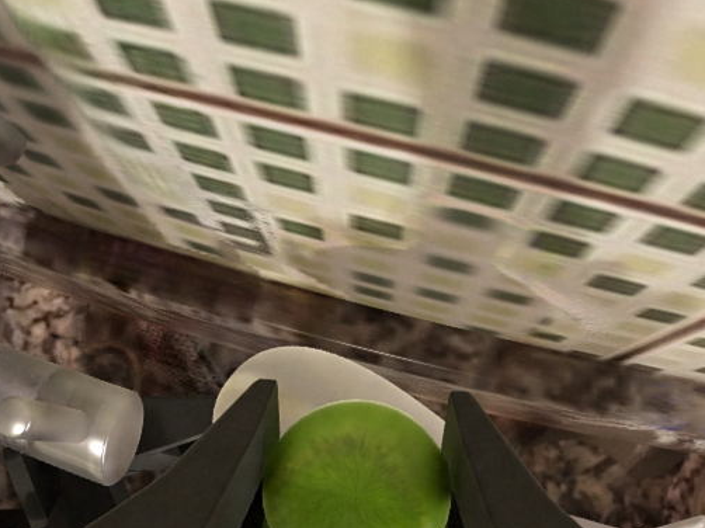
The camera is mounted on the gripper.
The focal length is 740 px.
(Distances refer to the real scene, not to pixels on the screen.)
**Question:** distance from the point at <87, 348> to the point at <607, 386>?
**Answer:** 235 mm

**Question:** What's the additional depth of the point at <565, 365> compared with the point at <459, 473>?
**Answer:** The gap is 161 mm.

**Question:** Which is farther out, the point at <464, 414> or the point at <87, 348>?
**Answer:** The point at <87, 348> is the more distant one.

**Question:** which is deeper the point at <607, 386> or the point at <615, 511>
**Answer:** My answer is the point at <615, 511>.

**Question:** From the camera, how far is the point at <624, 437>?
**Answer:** Around 306 mm.

